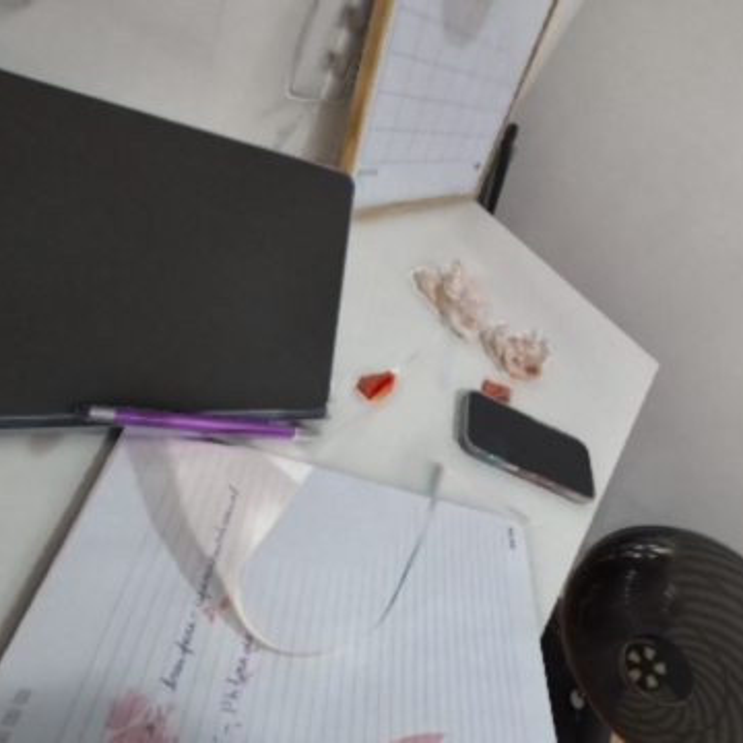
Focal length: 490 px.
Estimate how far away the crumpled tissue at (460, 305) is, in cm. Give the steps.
Physical size ≈ 10.3 cm
Edge pixels: (427, 266), (481, 329)
Size in pixels = √((481 − 427)² + (329 − 266)²) = 83 px
Depth = focal length × physical size ÷ size in pixels = 490 × 10.3 ÷ 83 = 60.8 cm
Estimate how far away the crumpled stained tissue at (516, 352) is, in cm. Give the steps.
Physical size ≈ 7.0 cm
Edge pixels: (489, 346), (548, 359)
Size in pixels = √((548 − 489)² + (359 − 346)²) = 60 px
Depth = focal length × physical size ÷ size in pixels = 490 × 7.0 ÷ 60 = 57.2 cm
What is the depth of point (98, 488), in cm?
25.4
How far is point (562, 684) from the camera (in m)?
1.14
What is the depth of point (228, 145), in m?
0.29
